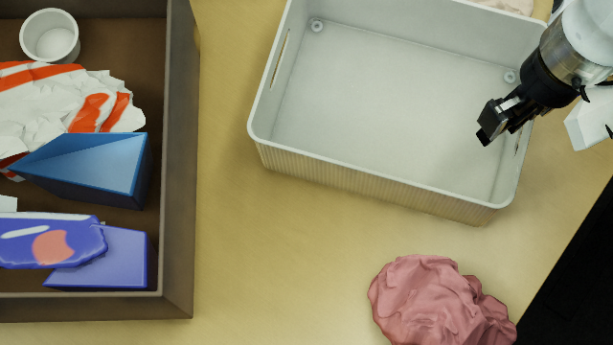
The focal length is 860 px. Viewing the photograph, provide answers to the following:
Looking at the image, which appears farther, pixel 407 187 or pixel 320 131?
pixel 320 131

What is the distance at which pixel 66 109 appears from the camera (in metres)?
1.15

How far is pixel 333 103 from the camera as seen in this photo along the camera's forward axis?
1.38 meters

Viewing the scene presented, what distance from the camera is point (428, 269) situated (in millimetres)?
1206

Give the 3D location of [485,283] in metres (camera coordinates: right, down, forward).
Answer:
(0.269, 0.167, 1.302)

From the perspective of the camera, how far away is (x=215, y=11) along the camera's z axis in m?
1.44

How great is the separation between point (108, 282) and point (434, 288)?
43.5 cm

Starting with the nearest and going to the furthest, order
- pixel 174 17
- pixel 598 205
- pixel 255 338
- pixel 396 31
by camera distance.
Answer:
pixel 174 17 < pixel 255 338 < pixel 396 31 < pixel 598 205

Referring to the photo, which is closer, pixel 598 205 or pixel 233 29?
pixel 233 29

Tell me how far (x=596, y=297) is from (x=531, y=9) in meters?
0.88

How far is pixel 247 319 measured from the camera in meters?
1.29

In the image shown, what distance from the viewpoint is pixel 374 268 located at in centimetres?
131.1

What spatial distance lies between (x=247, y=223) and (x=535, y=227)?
44.2cm

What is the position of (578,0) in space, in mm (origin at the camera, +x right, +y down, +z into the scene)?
(292, -185, 930)

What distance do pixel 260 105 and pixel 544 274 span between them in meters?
0.50

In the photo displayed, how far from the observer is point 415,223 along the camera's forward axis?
4.362ft

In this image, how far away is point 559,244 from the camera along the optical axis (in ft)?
4.32
